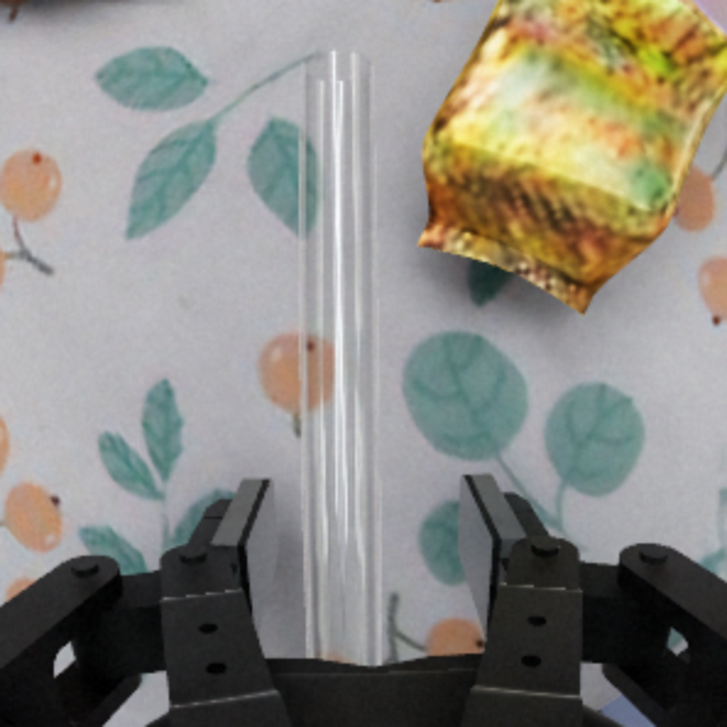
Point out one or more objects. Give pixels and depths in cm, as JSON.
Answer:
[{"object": "clear tube", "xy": [341, 219], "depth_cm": 15.7}, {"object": "yellow snack package", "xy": [635, 37], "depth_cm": 13.2}]

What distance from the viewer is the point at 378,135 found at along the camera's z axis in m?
0.178

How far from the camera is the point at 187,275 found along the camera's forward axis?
17.8 centimetres

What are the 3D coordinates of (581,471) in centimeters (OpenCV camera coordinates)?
(6.0, 3.0, 17.6)

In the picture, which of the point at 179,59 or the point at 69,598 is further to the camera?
the point at 179,59

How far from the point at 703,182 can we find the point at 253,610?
0.556 feet

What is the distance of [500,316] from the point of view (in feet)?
0.582

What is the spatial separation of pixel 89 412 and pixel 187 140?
8.1cm

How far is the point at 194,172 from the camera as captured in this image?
0.584 ft

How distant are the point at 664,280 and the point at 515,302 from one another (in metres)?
0.046

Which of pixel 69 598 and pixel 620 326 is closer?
pixel 69 598

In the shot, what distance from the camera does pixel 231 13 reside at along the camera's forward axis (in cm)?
17.7

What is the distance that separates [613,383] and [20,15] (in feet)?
0.709

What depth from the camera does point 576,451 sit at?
17.7 centimetres

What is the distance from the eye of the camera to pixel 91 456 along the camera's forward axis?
17.7cm

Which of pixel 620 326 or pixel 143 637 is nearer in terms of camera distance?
pixel 143 637

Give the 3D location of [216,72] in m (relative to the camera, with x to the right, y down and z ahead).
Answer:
(-0.042, -0.084, 0.177)

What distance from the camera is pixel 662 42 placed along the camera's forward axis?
131 mm
